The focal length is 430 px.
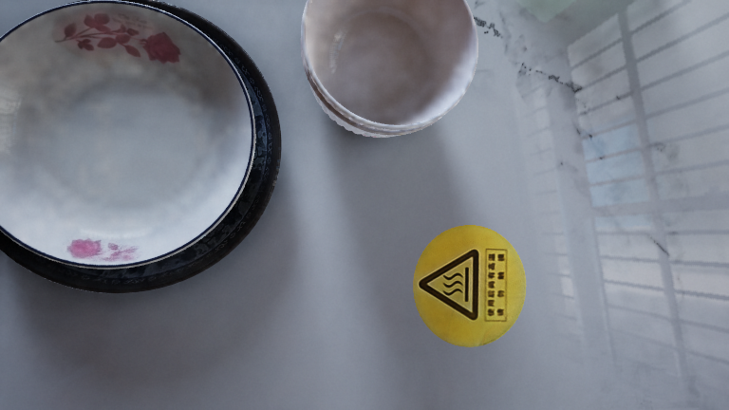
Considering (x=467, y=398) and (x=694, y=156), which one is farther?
(x=694, y=156)

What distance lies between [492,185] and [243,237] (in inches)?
8.08

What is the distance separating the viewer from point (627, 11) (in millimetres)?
397

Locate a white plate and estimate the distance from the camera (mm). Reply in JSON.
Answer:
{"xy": [91, 147], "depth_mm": 285}

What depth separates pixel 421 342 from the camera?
33.8 cm

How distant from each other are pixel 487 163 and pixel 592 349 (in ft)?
0.600

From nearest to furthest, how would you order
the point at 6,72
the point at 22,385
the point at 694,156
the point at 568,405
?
the point at 6,72 → the point at 22,385 → the point at 568,405 → the point at 694,156

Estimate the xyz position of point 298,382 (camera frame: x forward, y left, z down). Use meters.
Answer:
(0.318, 0.049, 0.132)

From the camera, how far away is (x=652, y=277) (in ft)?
1.249

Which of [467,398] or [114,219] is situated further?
[467,398]

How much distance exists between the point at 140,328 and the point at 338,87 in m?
0.222

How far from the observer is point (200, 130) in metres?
0.300

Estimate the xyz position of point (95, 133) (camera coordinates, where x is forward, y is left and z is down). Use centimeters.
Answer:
(28.6, 18.0, -4.8)

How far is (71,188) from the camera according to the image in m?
0.281

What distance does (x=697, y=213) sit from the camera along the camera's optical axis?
15.53 inches

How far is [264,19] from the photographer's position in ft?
1.091

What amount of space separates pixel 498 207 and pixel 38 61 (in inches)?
13.60

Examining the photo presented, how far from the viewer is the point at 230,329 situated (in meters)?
0.311
